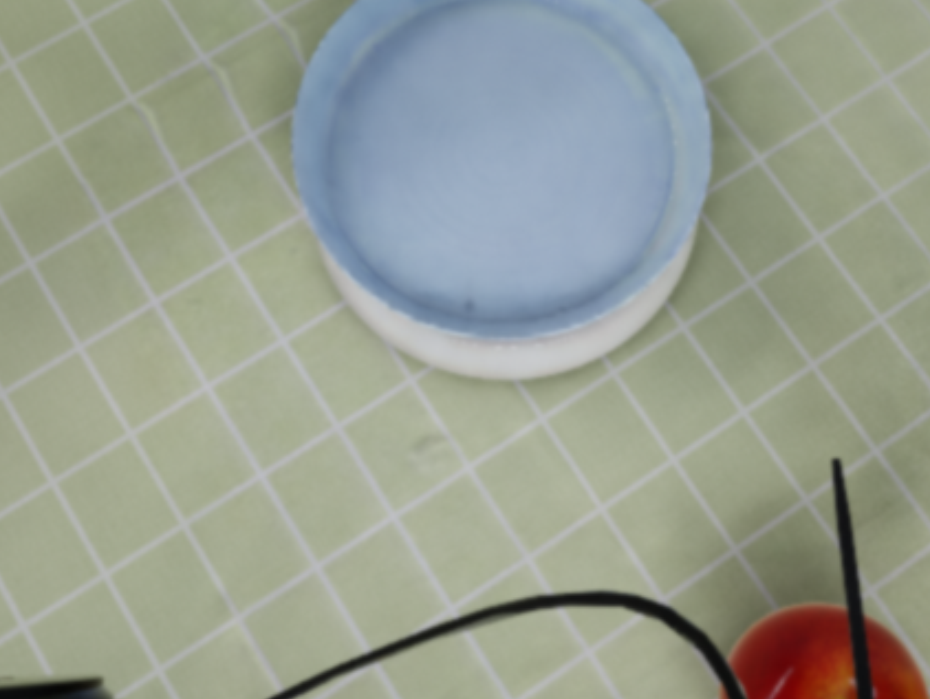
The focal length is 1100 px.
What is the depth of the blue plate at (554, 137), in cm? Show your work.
True span ~ 18.6 cm
Edges: (291, 145), (711, 145)
Span in the image = 711 - 291 = 420 px
Depth = focal length * true span / span in the image = 1100 * 18.6 / 420 = 48.7 cm
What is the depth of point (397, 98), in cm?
50.4
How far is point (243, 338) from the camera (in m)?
0.501
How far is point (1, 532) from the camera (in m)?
0.478
